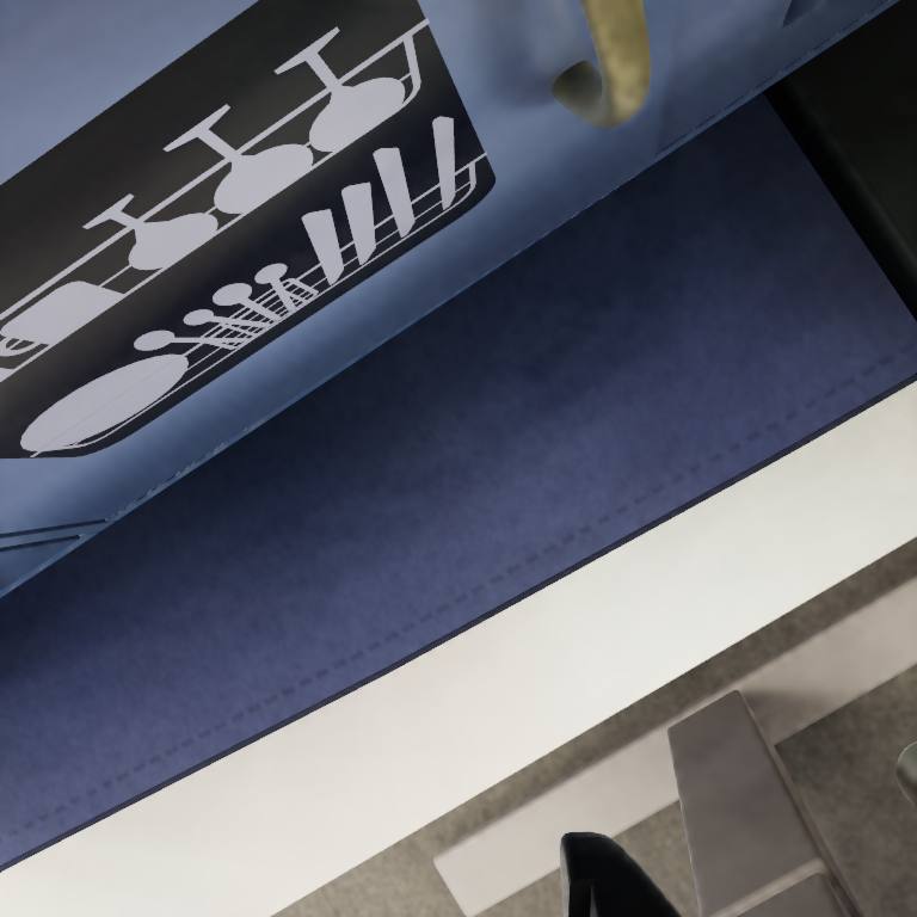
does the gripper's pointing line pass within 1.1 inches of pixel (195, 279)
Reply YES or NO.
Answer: NO
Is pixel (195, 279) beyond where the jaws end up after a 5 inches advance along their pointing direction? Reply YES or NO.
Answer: YES
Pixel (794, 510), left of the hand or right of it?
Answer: From what I can see, right.
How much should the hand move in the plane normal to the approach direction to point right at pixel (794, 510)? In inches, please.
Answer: Move 5.7 inches right and 5.3 inches down.
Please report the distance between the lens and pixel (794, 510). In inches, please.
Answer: Approximately 17.3 inches.
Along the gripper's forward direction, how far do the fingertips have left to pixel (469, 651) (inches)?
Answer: Looks like 11.8 inches.
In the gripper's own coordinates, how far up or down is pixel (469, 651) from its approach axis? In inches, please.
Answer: Go 7.9 inches down.
